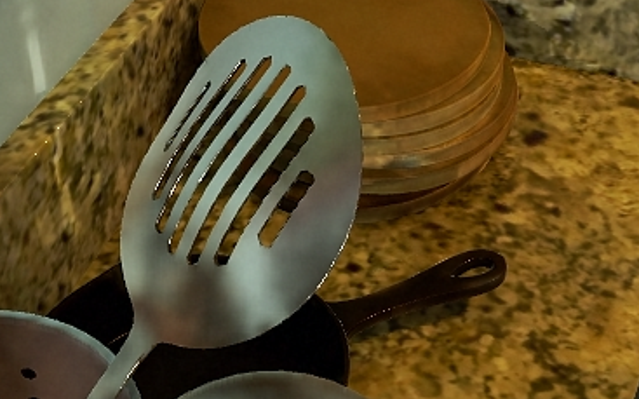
the spot at pixel (x=401, y=86) behind the slotted steel spoon at (x=270, y=284) (depth) (centimeters) ... 35.2
far object the spot at pixel (x=140, y=225) vs the spot at pixel (x=73, y=164) ... spot at pixel (x=73, y=164)
more distant: the spot at pixel (x=385, y=96) or the spot at pixel (x=305, y=270) ... spot at pixel (x=385, y=96)
true distance the spot at pixel (x=401, y=86) to the brown disc at (x=408, y=182) (centimeters) ... 5.5
viewer distance to the brown disc at (x=408, y=182) (centimeters) ... 73.3
the slotted steel spoon at (x=270, y=284) to the spot at pixel (x=305, y=270) dist (centimeters) ... 1.1
